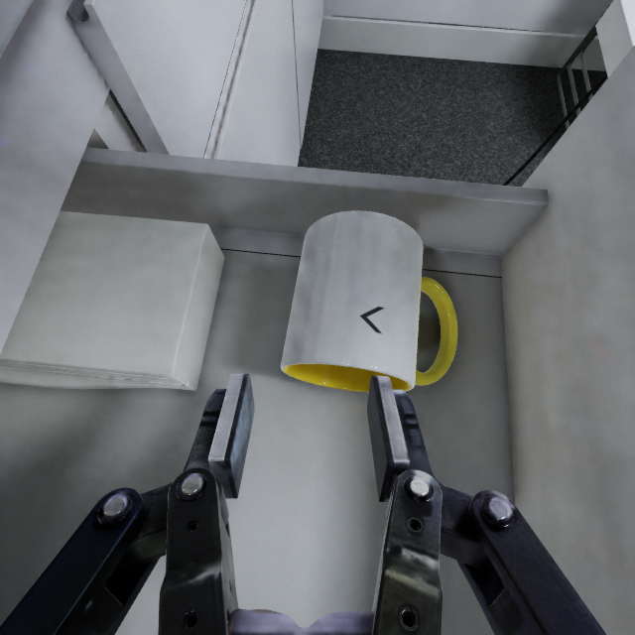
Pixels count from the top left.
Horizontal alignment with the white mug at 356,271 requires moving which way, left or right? From what I can see, right.
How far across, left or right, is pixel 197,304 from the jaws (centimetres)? Maybe 7.8 centimeters to the left.
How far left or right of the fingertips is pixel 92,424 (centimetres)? 15.5 centimeters to the left, approximately.
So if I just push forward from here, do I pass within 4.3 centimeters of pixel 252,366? No.
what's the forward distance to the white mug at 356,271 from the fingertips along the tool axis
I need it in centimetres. 8.1 centimeters ahead.
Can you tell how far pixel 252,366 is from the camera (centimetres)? That's 26.7 centimeters.
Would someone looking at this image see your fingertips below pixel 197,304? Yes.
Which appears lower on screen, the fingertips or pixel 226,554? In the image, pixel 226,554 appears lower than the fingertips.
